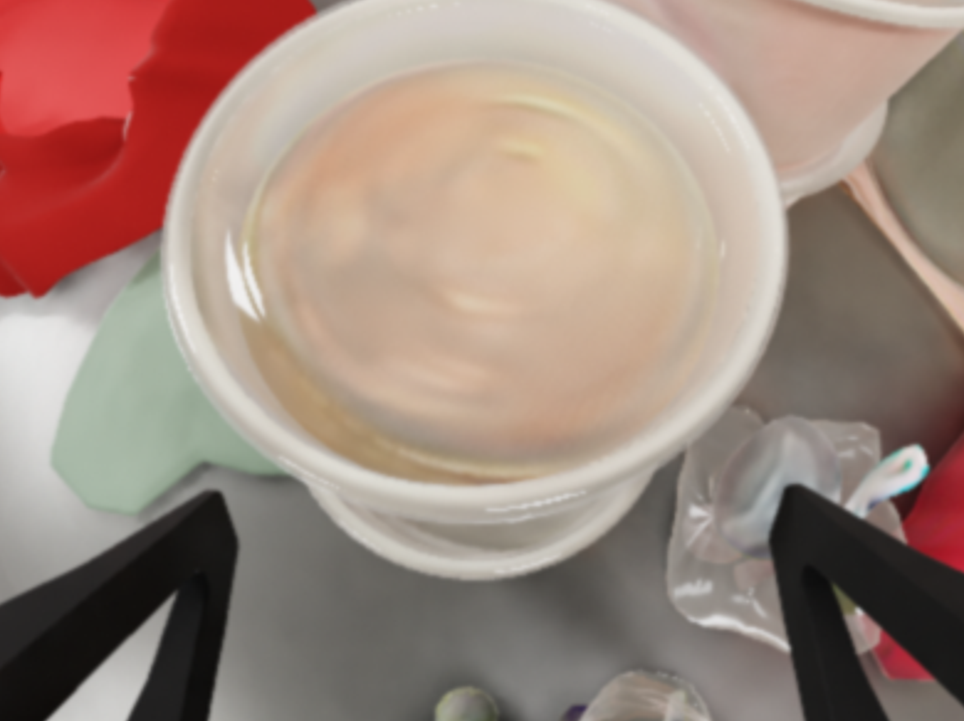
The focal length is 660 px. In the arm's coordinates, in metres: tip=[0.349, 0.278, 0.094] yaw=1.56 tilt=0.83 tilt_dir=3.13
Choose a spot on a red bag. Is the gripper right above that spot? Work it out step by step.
Red bag: at (45, 8)
Spot straight below the gripper: (503, 532)
Gap right in the picture ≈ -0.291 m
Gap up in the picture ≈ 0.308 m
Picture right, in the arm's axes = (cos(yaw), sin(yaw)) = (cos(1.56), sin(1.56)) = (0.011, 1.000)
Picture up, in the arm's axes = (-sin(yaw), cos(yaw)) = (-1.000, 0.011)
Move = gap right × picture right + gap up × picture up = -0.291 × (0.011, 1.000) + 0.308 × (-1.000, 0.011) = (-0.311, -0.288) m
New position = tip + move = (0.349, 0.278) + (-0.311, -0.288) = (0.038, -0.010) m
Distance to move = √((-0.311)² + (-0.288)²) = 0.424 m
Lined up (within 0.02 m)? 0.424 ≥ 0.02, so no
